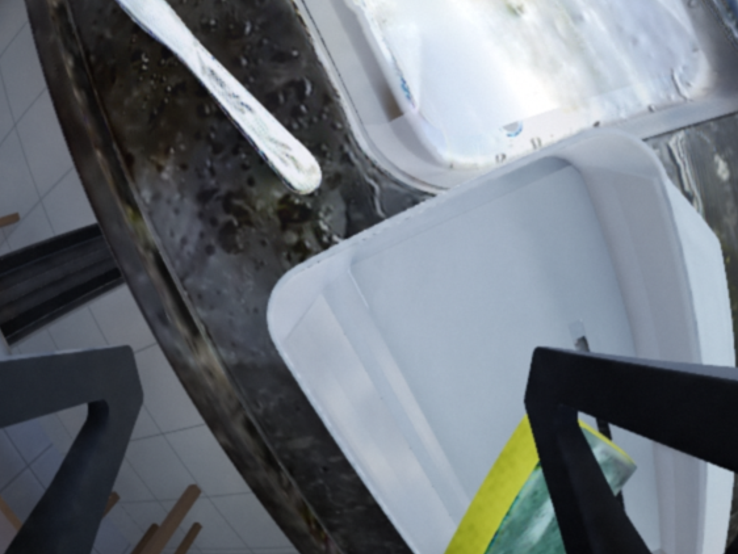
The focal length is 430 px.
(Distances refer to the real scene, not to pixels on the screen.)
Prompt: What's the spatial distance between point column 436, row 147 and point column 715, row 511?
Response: 11.0 inches.

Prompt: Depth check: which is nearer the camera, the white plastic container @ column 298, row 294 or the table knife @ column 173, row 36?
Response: The white plastic container.

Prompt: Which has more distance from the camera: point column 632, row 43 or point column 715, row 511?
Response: Point column 632, row 43.

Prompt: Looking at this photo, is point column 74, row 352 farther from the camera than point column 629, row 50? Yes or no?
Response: No.

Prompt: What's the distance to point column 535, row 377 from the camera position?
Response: 3.3 inches.

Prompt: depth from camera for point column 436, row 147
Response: 11.5 inches.

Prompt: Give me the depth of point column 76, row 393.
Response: 2.4 inches.

